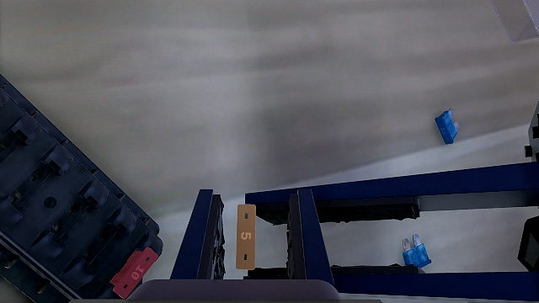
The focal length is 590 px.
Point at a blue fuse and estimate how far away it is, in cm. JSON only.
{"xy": [442, 119], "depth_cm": 36.2}
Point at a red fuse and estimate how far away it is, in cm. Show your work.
Location: (141, 265)
Edge pixels: (115, 292), (150, 249)
Size in pixels = √((150 − 115)² + (292 − 249)²) = 55 px
Actual size ≈ 1.9 cm
Depth = focal length × actual size ÷ size in pixels = 590 × 1.9 ÷ 55 = 20.4 cm
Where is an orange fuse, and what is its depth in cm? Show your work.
Location: (246, 237)
Edge pixels: (245, 269), (246, 204)
Size in pixels = √((246 − 245)² + (269 − 204)²) = 65 px
Actual size ≈ 1.9 cm
Depth = focal length × actual size ÷ size in pixels = 590 × 1.9 ÷ 65 = 17.2 cm
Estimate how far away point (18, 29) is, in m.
0.22
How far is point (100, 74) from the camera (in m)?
0.24
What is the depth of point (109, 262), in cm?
21.1
